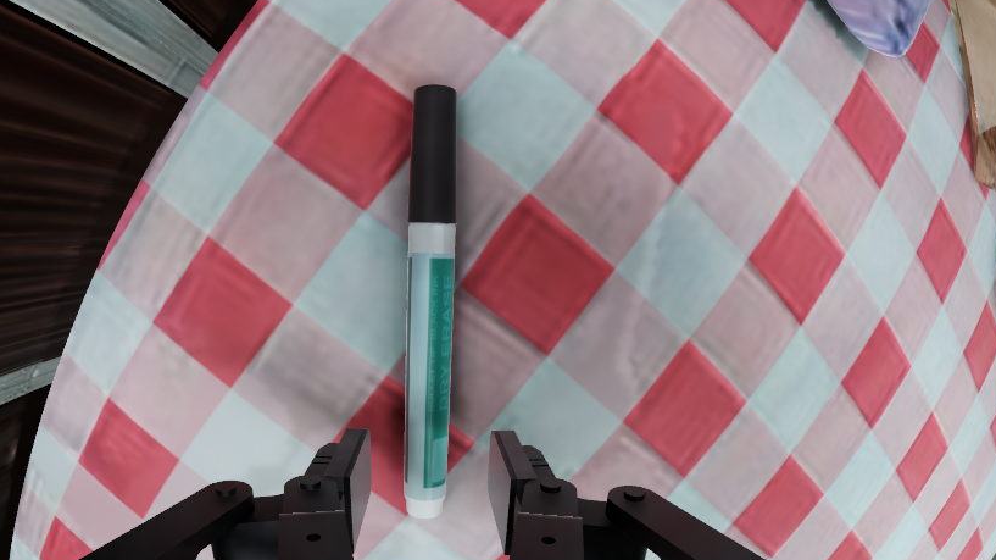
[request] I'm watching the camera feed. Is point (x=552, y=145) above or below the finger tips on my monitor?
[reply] above
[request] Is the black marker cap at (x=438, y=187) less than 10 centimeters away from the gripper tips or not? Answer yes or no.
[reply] yes
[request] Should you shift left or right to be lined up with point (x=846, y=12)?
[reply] right
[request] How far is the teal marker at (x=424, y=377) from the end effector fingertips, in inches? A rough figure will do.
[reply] 1
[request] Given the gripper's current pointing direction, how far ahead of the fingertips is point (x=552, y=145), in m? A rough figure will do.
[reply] 0.03
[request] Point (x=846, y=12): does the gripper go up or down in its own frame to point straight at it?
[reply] up
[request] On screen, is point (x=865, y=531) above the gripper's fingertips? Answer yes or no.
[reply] no
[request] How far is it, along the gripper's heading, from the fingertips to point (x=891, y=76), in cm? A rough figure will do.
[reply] 3
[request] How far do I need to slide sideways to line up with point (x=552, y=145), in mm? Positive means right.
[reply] 42
